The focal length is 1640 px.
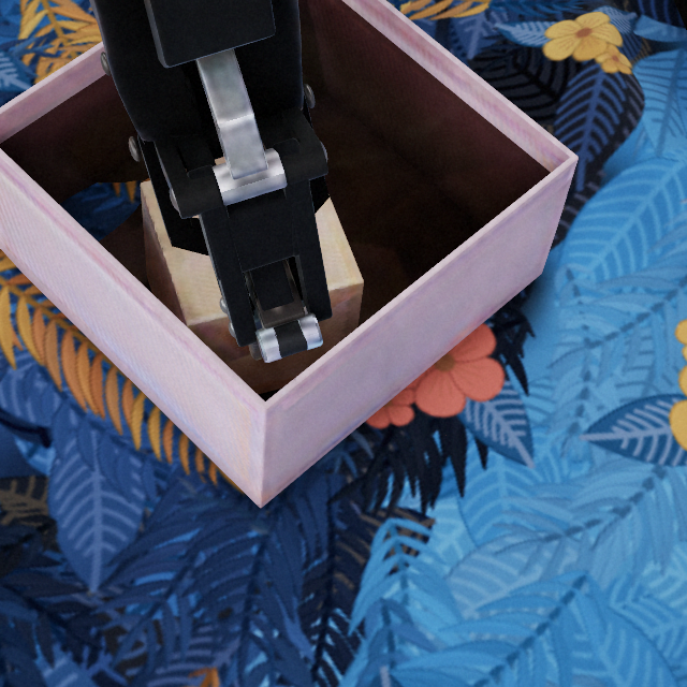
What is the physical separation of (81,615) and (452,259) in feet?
0.543

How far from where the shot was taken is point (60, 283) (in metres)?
0.572

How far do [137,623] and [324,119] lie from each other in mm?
221

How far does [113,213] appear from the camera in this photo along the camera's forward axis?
2.014ft

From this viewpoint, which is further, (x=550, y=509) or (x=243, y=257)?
(x=550, y=509)

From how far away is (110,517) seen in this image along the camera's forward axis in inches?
21.75

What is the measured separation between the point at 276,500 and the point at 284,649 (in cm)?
5.5

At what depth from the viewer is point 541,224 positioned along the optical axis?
1.876 feet

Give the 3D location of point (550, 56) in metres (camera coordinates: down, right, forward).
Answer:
(-0.116, 0.083, 0.661)

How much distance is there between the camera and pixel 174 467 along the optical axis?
565mm

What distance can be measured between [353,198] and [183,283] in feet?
0.377

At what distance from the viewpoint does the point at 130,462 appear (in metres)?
0.565

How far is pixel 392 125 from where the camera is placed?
2.059 ft

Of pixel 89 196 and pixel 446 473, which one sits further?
pixel 89 196

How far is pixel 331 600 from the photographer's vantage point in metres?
0.544

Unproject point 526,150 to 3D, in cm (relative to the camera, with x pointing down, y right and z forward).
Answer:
(-6.7, 6.4, 57.0)

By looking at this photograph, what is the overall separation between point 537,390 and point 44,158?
19.5 centimetres

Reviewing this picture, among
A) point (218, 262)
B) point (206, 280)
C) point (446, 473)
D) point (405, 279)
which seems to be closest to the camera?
point (218, 262)

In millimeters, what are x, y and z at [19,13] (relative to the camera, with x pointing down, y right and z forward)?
(-134, -132, 666)

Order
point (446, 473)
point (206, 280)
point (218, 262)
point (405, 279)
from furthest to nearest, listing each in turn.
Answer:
point (405, 279) > point (446, 473) > point (206, 280) > point (218, 262)

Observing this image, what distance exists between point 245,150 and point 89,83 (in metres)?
0.173

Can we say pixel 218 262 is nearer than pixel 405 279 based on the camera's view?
Yes

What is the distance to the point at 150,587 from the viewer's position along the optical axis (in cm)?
53.7
